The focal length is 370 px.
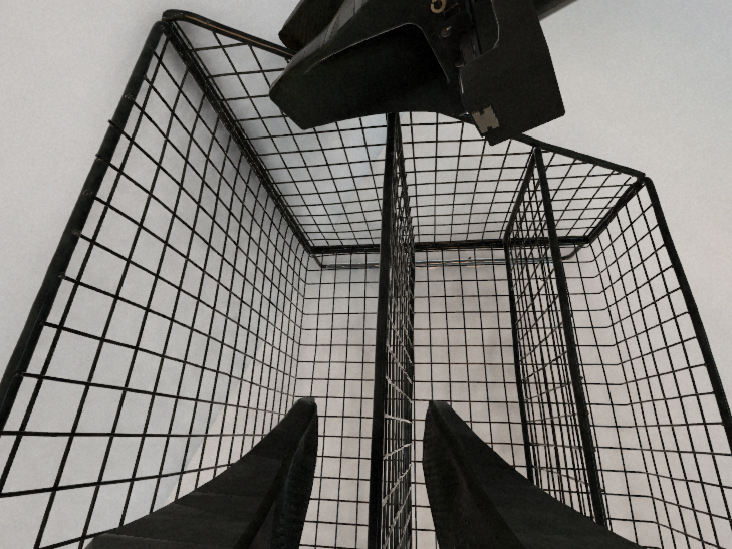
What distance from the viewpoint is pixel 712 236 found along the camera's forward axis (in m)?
0.316

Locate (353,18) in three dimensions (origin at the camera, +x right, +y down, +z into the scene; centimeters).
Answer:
(-0.3, -7.4, 10.5)

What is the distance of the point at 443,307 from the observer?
0.324 m

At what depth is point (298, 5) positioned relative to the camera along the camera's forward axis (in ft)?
0.492

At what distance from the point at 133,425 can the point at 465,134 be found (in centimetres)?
38.8

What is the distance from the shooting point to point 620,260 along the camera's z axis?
319 millimetres

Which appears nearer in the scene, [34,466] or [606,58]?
[34,466]

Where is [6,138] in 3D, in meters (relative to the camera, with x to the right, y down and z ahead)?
(-0.118, -0.045, 0.120)

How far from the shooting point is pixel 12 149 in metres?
0.123

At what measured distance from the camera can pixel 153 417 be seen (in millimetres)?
240

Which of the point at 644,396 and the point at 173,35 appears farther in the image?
the point at 644,396

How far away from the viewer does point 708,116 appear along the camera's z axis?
36.2 centimetres

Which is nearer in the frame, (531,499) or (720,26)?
(531,499)

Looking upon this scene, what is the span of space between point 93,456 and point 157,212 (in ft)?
0.478

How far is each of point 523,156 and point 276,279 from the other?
10.85 inches

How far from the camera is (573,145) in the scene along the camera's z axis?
1.215 feet

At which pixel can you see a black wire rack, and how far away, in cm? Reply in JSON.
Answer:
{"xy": [2, 394], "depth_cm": 8.5}

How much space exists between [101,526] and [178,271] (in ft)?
0.587
